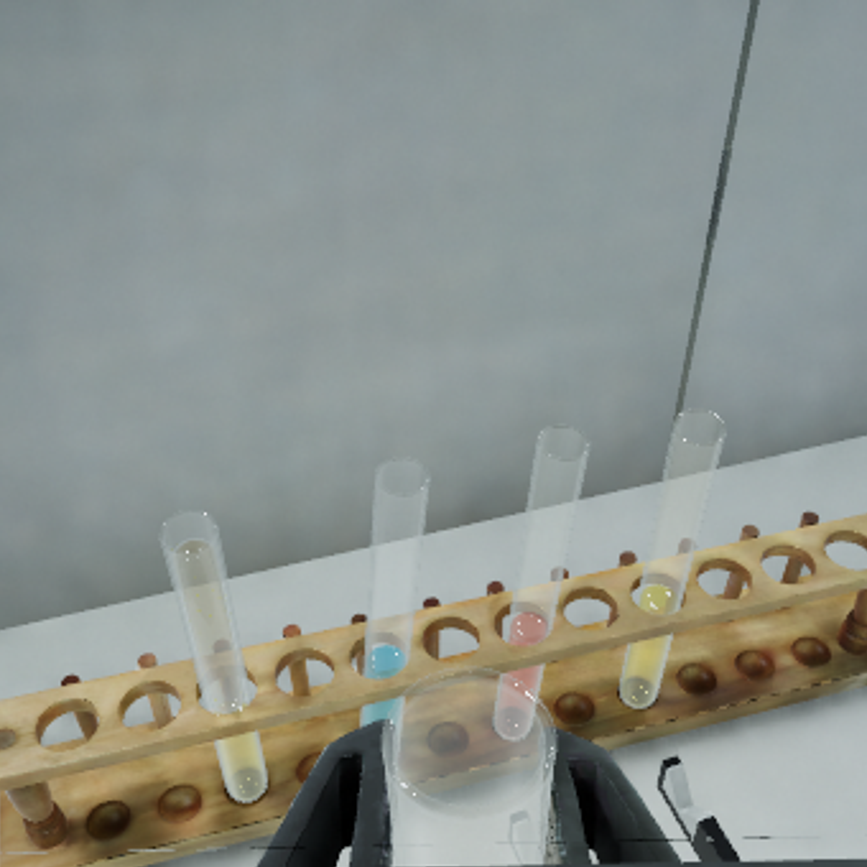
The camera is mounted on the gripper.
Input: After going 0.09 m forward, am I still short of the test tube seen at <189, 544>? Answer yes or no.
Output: yes
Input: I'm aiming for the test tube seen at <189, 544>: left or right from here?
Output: I'm going with left.
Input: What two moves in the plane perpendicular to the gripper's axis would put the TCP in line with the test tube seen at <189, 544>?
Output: It's 0.085 m left and 0.057 m down.
